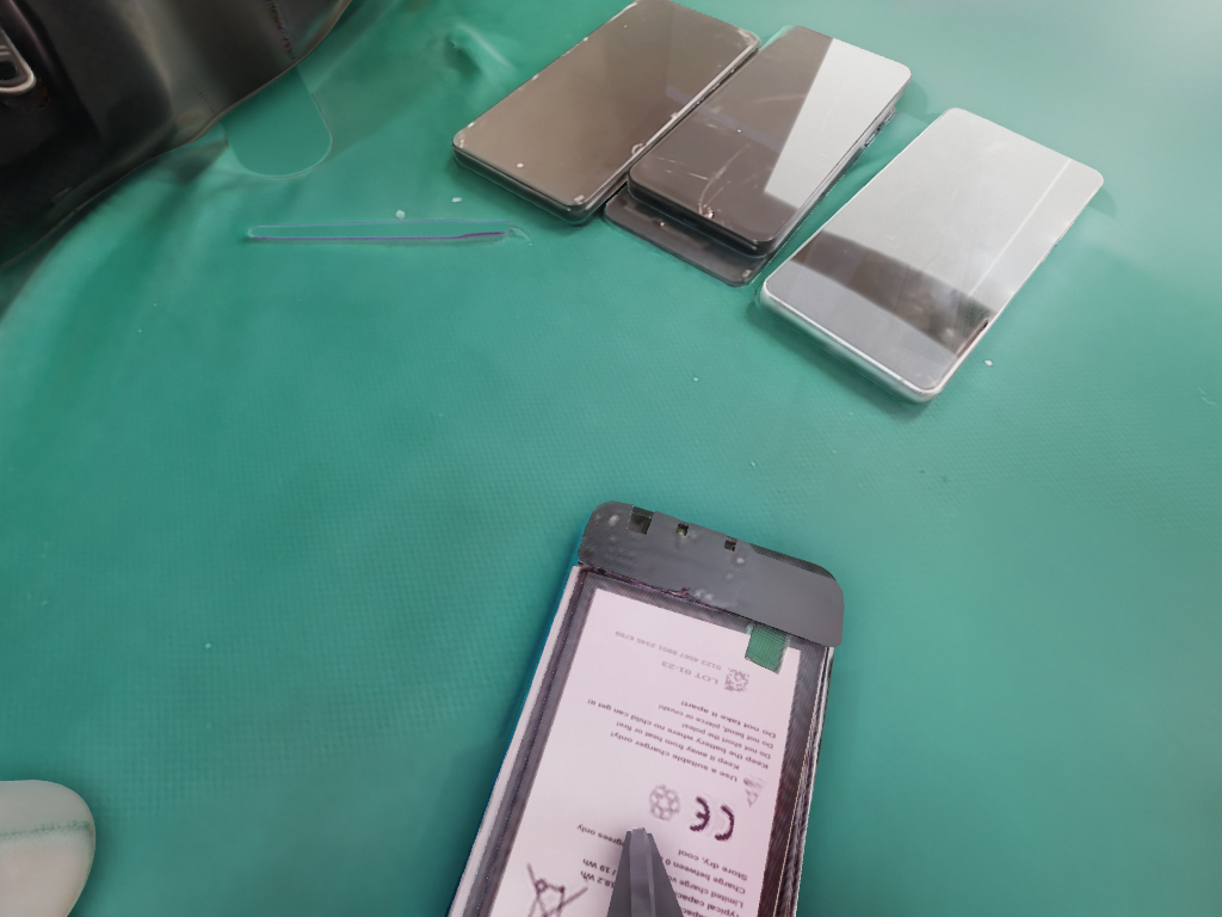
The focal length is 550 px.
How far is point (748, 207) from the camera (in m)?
0.233
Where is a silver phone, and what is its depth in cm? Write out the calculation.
Location: (974, 199)
Edges: (862, 187), (1009, 303)
Size in the image = √((1009 - 862)² + (303 - 187)²) = 187 px
True size ≈ 7.7 cm
Depth = focal length × true size / size in the image = 550 × 7.7 / 187 = 22.6 cm
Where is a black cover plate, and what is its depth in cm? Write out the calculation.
Location: (721, 570)
Edges: (584, 527), (843, 613)
Size in the image = √((843 - 584)² + (613 - 527)²) = 273 px
True size ≈ 7.3 cm
Depth = focal length × true size / size in the image = 550 × 7.3 / 273 = 14.7 cm
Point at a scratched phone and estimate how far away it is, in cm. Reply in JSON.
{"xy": [759, 139], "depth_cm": 25.3}
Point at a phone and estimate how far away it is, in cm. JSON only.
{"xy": [623, 112], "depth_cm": 26.1}
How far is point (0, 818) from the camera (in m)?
0.122
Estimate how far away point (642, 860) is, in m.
0.113
